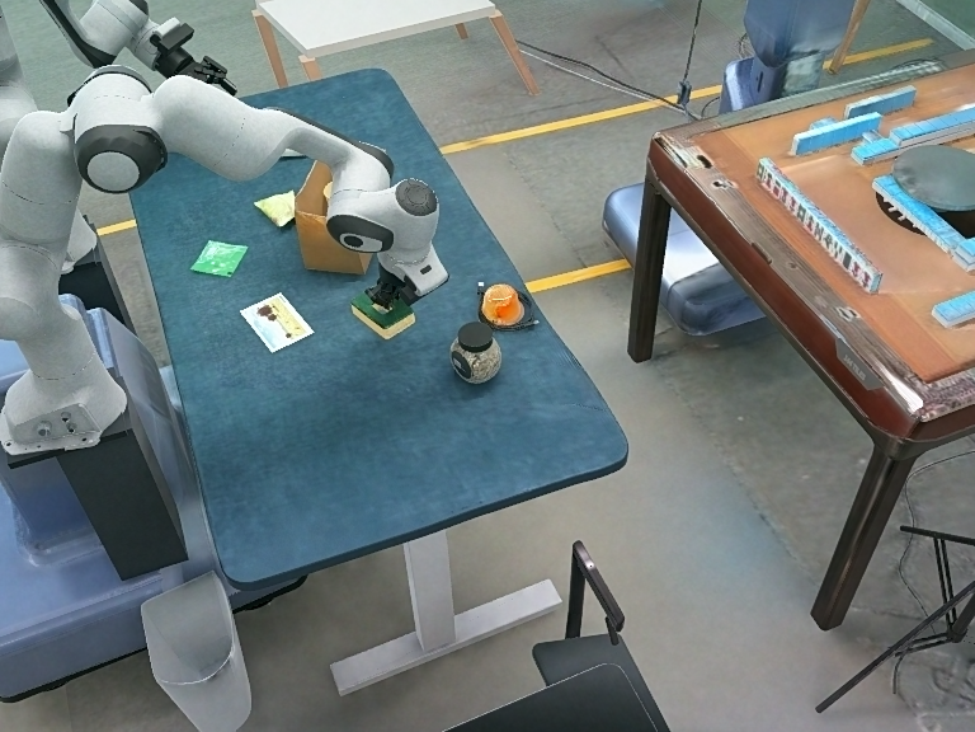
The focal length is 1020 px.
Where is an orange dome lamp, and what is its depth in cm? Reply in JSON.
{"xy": [504, 311], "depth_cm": 198.7}
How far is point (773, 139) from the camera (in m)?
2.419
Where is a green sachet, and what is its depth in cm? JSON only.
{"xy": [222, 254], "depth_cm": 215.3}
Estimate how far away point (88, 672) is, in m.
2.220
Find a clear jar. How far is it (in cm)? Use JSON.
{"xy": [481, 362], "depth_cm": 184.7}
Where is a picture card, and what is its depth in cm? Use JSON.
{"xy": [269, 313], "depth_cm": 204.1}
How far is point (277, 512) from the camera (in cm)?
170.9
